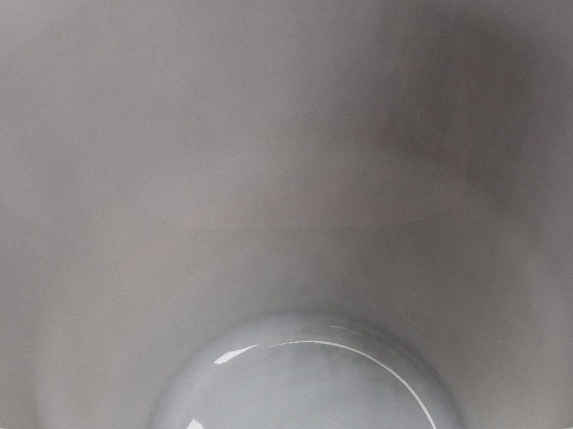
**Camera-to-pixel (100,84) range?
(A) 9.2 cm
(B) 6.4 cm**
A

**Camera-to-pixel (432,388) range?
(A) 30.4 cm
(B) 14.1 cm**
B

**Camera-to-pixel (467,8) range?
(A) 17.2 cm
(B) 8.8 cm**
B

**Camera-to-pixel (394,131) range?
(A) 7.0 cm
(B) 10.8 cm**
B

